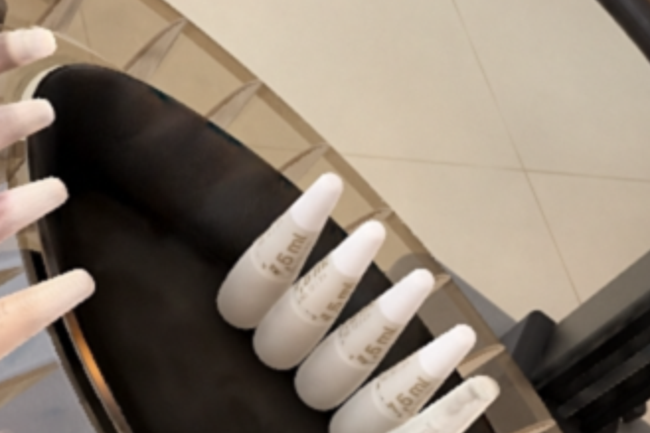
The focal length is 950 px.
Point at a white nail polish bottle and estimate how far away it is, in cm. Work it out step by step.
Position in the image: (287, 346)
Edge pixels: (269, 311), (314, 345)
Size in pixels = √((314 − 269)² + (345 − 311)²) = 56 px
True size ≈ 2.2 cm
Depth = focal length × true size ÷ size in pixels = 950 × 2.2 ÷ 56 = 37.3 cm
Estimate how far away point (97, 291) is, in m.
0.360
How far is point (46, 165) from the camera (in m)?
0.351
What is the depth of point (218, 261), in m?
0.395
